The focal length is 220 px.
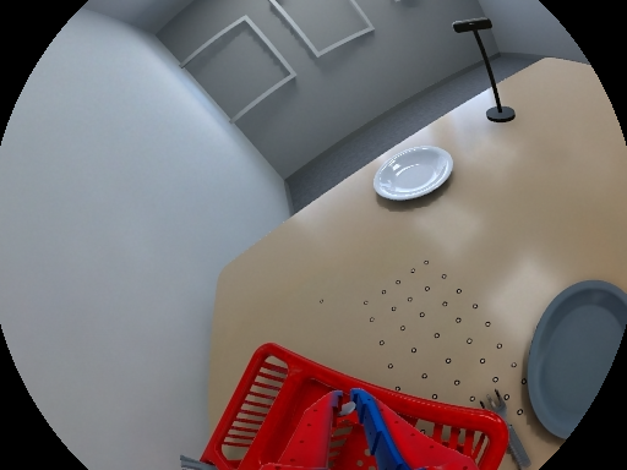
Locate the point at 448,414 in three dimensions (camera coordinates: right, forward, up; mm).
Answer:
(103, 110, -137)

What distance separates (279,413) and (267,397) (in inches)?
3.09

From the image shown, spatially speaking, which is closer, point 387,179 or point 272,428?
point 272,428

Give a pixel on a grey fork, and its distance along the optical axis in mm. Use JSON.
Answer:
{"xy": [499, 408], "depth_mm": 114}

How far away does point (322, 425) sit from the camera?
0.063 metres

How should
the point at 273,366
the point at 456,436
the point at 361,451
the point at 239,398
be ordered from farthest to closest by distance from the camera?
the point at 273,366 → the point at 239,398 → the point at 361,451 → the point at 456,436

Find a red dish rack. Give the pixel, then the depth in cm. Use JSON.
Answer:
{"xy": [290, 399], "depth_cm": 19.5}

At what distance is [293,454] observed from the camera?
0.047 meters

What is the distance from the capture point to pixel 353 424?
0.181m

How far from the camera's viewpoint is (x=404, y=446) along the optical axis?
0.152ft

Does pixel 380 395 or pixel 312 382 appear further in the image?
pixel 312 382

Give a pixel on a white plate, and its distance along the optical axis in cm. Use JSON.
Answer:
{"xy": [393, 178], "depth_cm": 44.4}

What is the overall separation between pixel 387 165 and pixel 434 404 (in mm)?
448

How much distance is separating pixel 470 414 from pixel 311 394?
0.165 meters

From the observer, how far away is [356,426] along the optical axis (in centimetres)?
18.7

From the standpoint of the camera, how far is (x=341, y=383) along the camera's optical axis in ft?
0.592

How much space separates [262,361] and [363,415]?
0.222 metres

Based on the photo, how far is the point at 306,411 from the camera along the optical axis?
0.073 metres

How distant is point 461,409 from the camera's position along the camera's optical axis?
0.107 metres

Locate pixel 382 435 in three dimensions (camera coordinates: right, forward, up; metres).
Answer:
(0.025, 0.055, -0.072)
